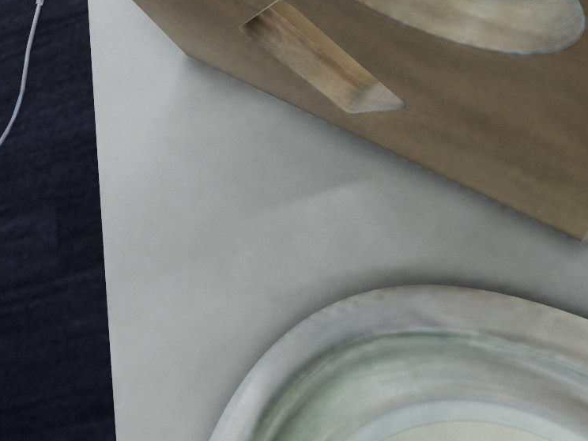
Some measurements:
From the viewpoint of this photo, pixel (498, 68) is 9 centimetres away.
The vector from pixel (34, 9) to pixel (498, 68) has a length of 135 centimetres.
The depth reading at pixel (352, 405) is 16 centimetres.
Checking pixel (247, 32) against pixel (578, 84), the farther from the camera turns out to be pixel (247, 32).
